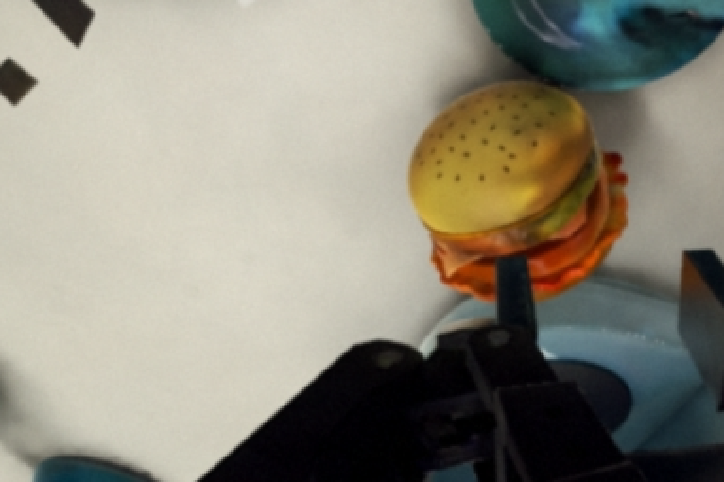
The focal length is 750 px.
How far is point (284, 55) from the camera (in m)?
0.281
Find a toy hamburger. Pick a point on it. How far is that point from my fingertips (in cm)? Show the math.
Where the fingertips would meet: at (602, 291), depth ≈ 16.8 cm
Toy hamburger: at (488, 152), depth ≈ 24.0 cm
Ahead = object depth − fingertip depth = 24.0 − 16.8 = 7.2 cm
Right of the fingertips ≈ -2.3 cm
Down from the fingertips ≈ -3.1 cm
Distance = √(ahead² + right² + down²) = √(7.2² + (-2.3)² + (-3.1)²) = 8.2 cm
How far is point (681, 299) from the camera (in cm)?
16.5
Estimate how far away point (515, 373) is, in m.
0.111
